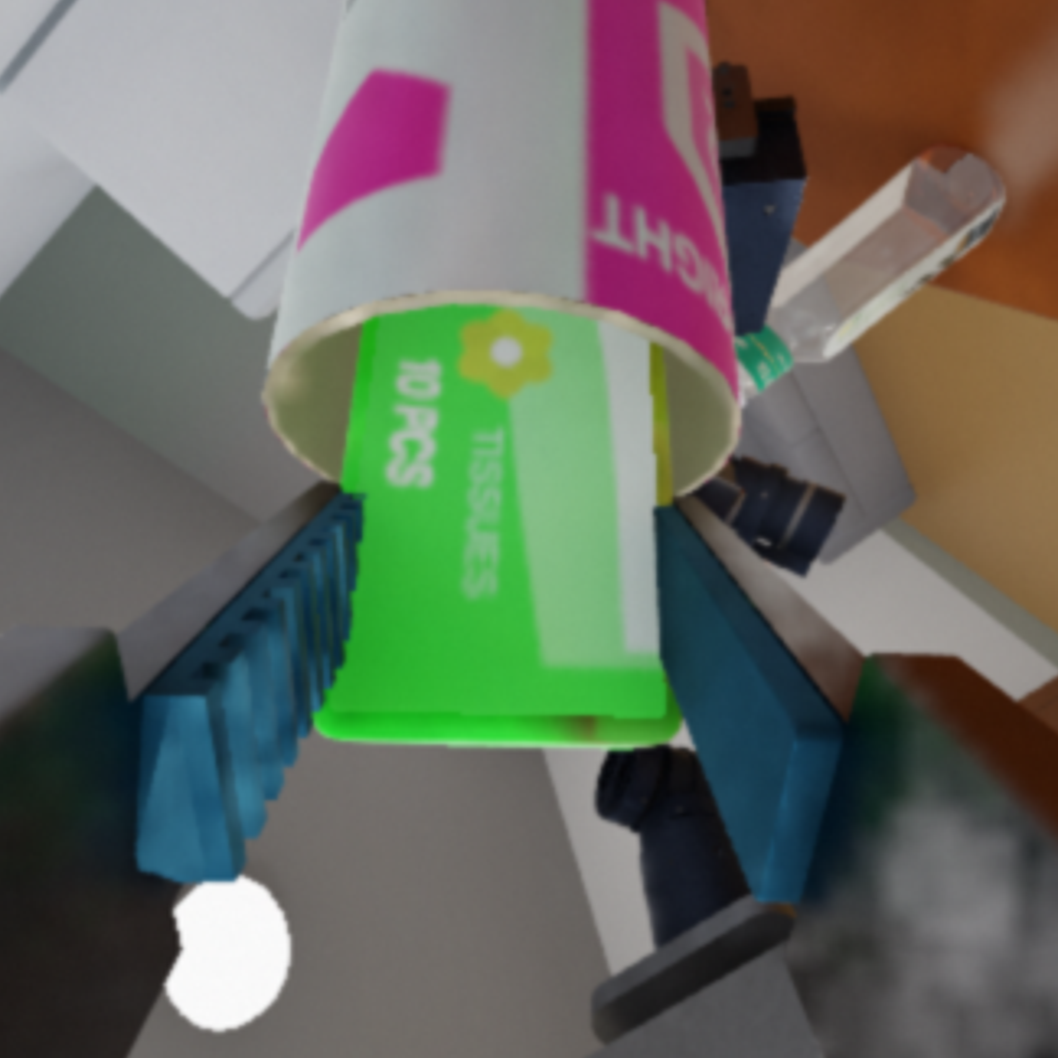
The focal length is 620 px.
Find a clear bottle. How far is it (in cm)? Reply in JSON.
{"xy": [925, 223], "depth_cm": 38.0}
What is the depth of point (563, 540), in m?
0.080
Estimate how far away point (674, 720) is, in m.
0.073
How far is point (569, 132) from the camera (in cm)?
7.0
